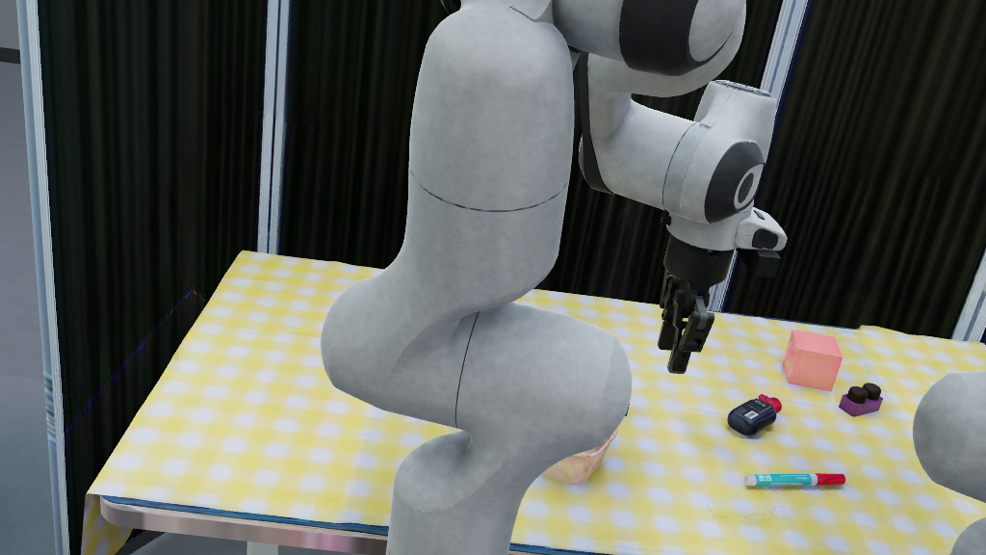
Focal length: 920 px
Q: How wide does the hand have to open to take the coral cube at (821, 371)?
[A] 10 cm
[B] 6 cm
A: [A]
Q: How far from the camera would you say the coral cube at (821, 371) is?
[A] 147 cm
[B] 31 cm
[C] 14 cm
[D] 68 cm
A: [A]
